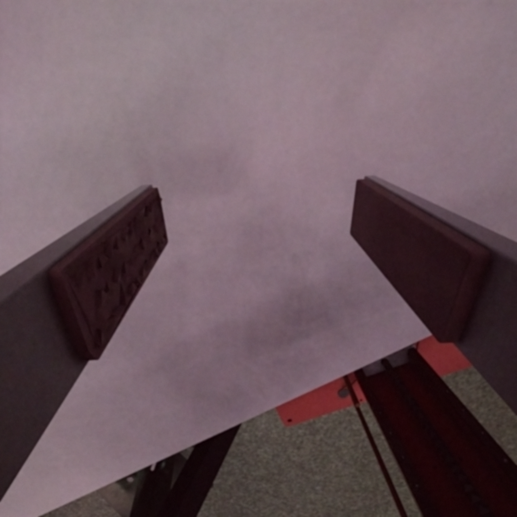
Q: L/R offset to point (443,74) from the tips? Measure in cm.
A: Right 9.2 cm
Q: Is point (114,29) inside 7 cm of the manipulator's finger tips?
A: No
Q: What's the along-axis gap between the gripper tips and point (297,309)? Measure in cm.
A: 5.2 cm
Q: Which one, up or down in the camera frame, makes the tool point straight at point (443,74)?
A: Up
Q: How far ahead, along the approach direction, is point (443,74) from the gripper fingers? Measure in cm.
A: 7.0 cm
Q: Up or down, in the image from the gripper's camera, to point the fingers at point (297,309)?
A: Down
Q: Do we move right or left to line up with point (297,309)?
A: Right
